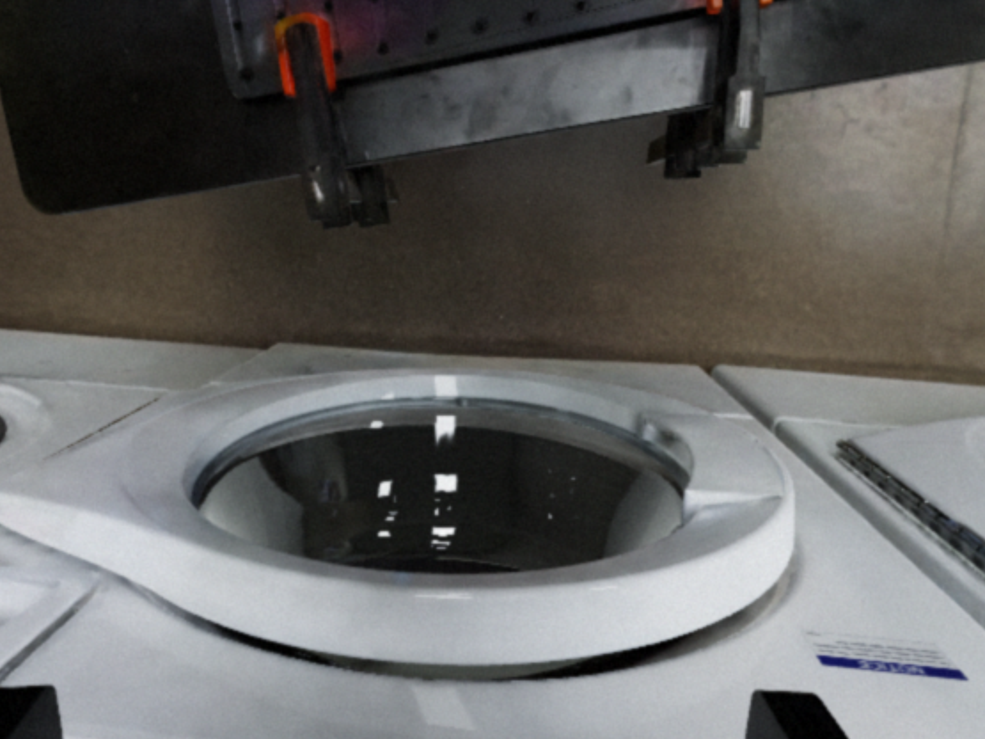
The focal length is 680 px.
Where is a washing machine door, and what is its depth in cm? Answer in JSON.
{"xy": [423, 558], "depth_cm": 72.7}
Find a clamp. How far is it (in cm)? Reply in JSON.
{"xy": [733, 107], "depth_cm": 30.8}
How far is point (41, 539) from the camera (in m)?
0.46
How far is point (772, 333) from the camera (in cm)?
107.9
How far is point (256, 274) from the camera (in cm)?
118.3
